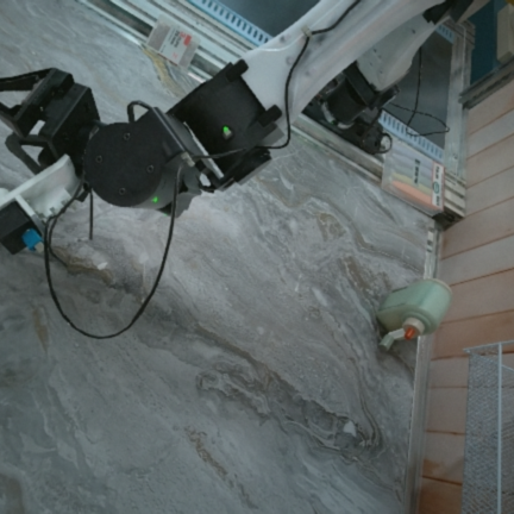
How wide is the pale green pencil sharpener seen at (408, 315), for grasping purposes? (in mm) approx. 105 mm
What's the depth to the pale green pencil sharpener seen at (408, 315)? (in mm) approx. 579 mm
